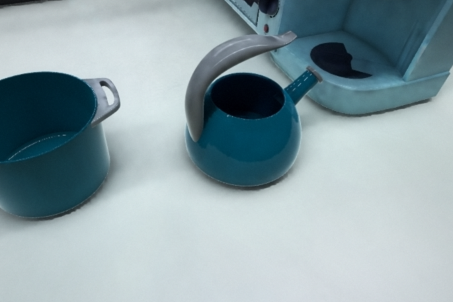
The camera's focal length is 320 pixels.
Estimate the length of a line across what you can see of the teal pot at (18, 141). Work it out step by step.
Physical size: about 12.4 cm
Edges: (5, 211), (22, 74)
Size in pixels = sqrt((22 - 5)^2 + (211 - 74)^2) = 138 px
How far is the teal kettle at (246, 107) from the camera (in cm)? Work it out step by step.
Physical size: about 13.7 cm
Edges: (221, 181), (271, 35)
Size in pixels = sqrt((271 - 221)^2 + (181 - 35)^2) = 154 px
Distance = focal length * physical size / size in pixels = 320 * 13.7 / 154 = 28.5 cm
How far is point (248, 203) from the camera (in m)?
0.30
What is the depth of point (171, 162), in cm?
32.9
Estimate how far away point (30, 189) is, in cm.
24.5
